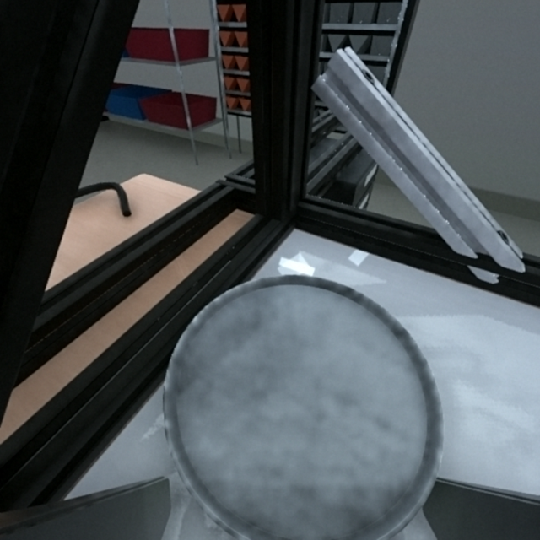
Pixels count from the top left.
the spot at (180,369) lateral displacement relative to the gripper:
0.038 metres to the left.
the spot at (477,266) sideways distance from gripper:
0.111 metres to the right.
left-right and up-down from the tool axis to the spot at (44,410):
0.086 metres to the left and 0.013 metres up.
the spot at (180,369) up/down offset (gripper frame):
0.029 metres up.
